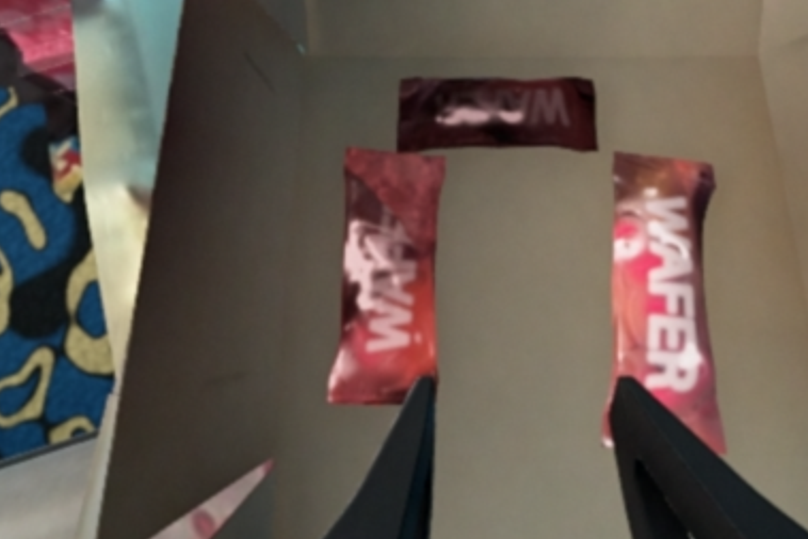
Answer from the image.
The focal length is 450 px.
**Along whichever side is longest, how long is the wafer packet at (525, 120)?**
Approximately 7.7 cm.

**Tell me if the wafer packet at (525, 120) would slide into a 6.7 cm opening without touching the sides.**
yes

**What's the distance from my viewpoint to the wafer packet at (525, 120)?**
Roughly 16.6 cm from the viewpoint.

